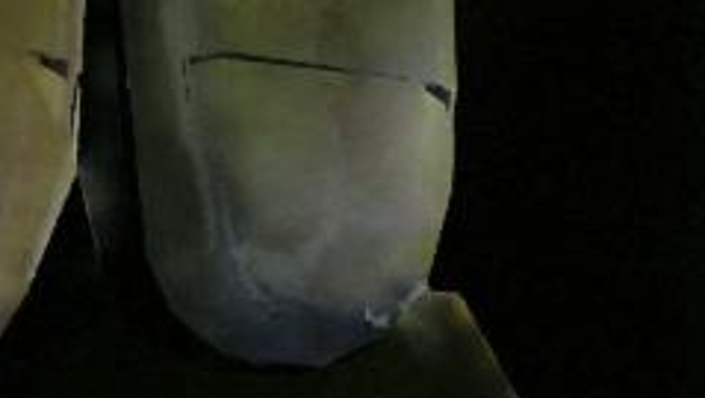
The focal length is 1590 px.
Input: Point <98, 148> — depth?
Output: 7.7 centimeters
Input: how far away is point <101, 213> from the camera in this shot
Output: 7.8 centimeters
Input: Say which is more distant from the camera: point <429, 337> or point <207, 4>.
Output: Point <429, 337>
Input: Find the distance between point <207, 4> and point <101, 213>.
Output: 1.4 centimeters
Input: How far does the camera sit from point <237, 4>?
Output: 7.0 centimeters
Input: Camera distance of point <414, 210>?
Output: 7.2 centimeters
